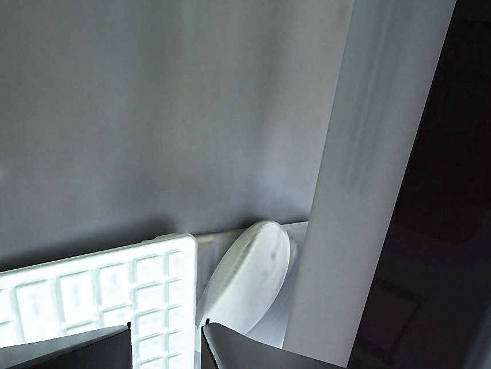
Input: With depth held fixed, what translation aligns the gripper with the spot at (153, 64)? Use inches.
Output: left by 0.6 inches, up by 3.8 inches
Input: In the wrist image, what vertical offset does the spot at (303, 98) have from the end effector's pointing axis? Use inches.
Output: up by 3.5 inches
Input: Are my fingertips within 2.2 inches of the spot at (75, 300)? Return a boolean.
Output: false
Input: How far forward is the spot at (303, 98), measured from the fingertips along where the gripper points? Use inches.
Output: 7.0 inches
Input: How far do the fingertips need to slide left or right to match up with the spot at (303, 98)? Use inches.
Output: right by 3.2 inches
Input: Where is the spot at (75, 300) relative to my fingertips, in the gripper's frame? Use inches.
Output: left by 2.2 inches, down by 1.0 inches, forward by 3.8 inches
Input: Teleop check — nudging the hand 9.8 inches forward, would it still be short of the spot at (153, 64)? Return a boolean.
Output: false
